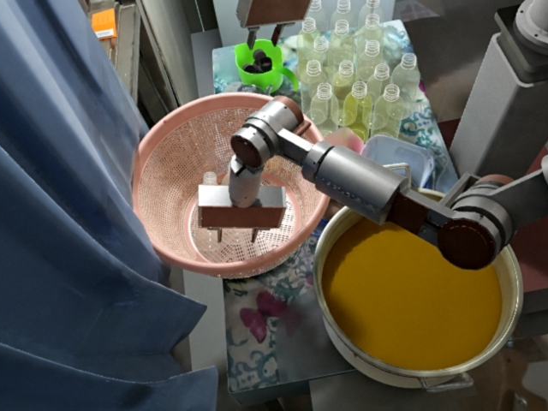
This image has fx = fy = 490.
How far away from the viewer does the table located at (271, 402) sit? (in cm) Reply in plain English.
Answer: Estimated at 128 centimeters.
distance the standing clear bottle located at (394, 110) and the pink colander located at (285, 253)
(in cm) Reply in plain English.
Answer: Around 42 centimeters.
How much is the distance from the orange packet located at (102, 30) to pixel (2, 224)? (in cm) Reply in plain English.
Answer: 75 centimeters
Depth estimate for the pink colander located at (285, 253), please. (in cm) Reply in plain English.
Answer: The camera is 85 centimeters from the pink colander located at (285, 253).
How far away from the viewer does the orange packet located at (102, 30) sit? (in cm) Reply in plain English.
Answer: 104 centimeters from the camera.
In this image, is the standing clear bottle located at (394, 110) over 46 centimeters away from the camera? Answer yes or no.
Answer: Yes
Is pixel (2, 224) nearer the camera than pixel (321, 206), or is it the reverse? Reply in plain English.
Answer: The closer one is pixel (2, 224).
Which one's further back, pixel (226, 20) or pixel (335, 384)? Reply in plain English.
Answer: Looks like pixel (226, 20).
